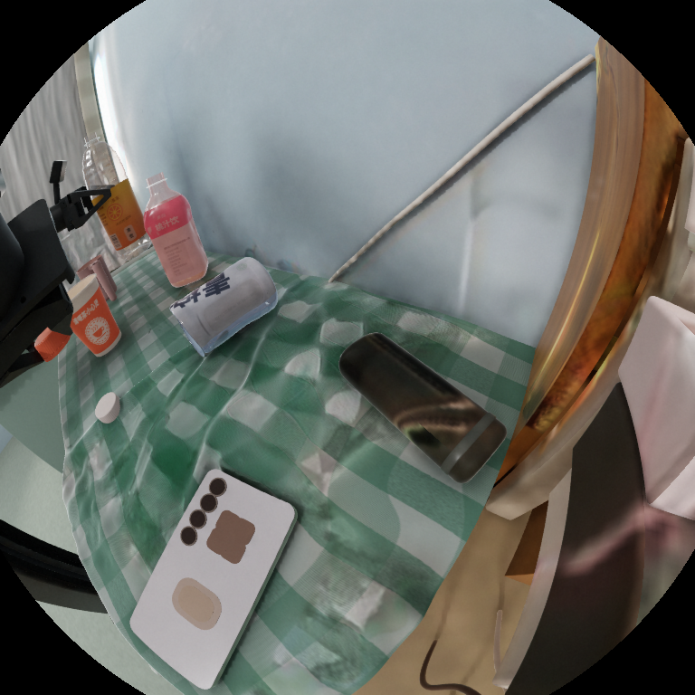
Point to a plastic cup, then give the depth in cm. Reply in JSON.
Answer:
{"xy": [241, 294], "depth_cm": 27.0}

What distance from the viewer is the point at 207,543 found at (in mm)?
137

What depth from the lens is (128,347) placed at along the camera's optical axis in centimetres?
32.0

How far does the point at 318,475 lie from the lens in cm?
18.0

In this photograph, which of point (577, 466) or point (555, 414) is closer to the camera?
point (577, 466)

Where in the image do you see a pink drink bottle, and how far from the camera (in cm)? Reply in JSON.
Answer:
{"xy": [181, 271], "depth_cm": 40.1}

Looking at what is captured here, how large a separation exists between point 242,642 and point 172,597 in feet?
0.18

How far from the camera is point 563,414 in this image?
0.24 metres

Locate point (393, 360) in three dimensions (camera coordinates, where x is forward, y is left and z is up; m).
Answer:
(0.205, -0.034, -0.010)

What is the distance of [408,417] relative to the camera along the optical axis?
17.5 centimetres

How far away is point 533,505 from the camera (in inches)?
6.38

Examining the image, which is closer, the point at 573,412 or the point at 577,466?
the point at 577,466

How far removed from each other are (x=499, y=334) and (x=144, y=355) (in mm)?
435

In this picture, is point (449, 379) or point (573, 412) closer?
point (573, 412)

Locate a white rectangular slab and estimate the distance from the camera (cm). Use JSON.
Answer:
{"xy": [220, 542], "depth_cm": 13.8}

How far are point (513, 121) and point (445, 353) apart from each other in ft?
0.69

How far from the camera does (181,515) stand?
15.9 cm

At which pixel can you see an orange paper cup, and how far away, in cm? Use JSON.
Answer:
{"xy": [89, 323], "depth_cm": 27.4}

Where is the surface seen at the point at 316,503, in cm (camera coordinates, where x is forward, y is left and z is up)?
(16.6, 2.1, -10.6)

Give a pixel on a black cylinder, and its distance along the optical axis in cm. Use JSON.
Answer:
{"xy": [464, 435], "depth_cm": 15.4}

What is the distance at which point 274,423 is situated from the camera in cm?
20.8

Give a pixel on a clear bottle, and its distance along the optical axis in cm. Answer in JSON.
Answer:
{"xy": [116, 223], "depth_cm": 34.8}

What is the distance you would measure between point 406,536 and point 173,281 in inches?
19.32
